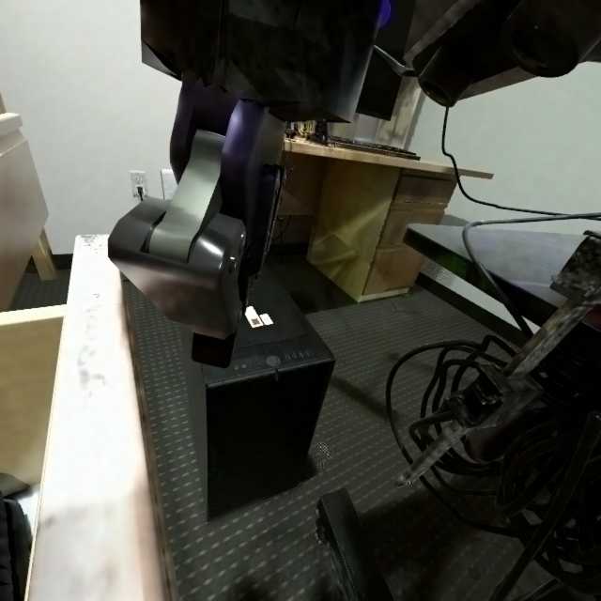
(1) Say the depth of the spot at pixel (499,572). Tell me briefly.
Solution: It's roughly 26.1 inches from the lens.
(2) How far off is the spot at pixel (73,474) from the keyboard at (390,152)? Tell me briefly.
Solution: 47.3 inches
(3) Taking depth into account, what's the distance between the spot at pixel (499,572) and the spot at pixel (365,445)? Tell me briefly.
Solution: 15.4 inches
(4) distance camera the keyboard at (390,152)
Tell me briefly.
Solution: That's 40.8 inches.
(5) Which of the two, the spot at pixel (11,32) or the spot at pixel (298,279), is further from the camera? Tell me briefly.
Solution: The spot at pixel (298,279) is the more distant one.
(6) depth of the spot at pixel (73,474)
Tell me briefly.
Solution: The camera is 2.4 inches from the spot at pixel (73,474).
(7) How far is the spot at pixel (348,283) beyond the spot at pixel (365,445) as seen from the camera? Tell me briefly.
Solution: Looks like 31.6 inches.
